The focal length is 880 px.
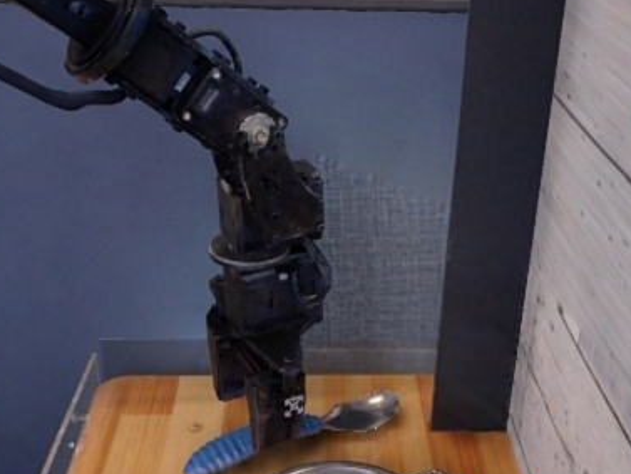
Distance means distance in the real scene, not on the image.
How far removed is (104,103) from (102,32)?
4.4 cm

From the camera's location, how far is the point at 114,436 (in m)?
0.512

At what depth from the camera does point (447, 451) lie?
0.501 meters

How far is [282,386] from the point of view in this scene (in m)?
0.435

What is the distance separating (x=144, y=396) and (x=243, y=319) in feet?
0.459

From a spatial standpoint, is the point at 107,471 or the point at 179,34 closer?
the point at 179,34

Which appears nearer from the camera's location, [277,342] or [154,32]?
[154,32]

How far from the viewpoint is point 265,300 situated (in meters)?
0.441

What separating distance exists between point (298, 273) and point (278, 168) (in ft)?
0.211

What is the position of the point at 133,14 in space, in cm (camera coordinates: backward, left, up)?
(-34.4, 7.0, 8.6)

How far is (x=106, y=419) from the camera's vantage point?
52.6 cm

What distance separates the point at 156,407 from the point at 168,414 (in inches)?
0.41

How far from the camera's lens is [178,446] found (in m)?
0.504

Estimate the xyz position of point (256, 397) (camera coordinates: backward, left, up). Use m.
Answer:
(-0.433, 0.029, -0.079)

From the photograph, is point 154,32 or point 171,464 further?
point 171,464

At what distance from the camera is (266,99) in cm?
38.9

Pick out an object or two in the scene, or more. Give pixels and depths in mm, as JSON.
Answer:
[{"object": "spoon", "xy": [382, 401], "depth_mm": 534}]

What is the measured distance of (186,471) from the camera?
475mm
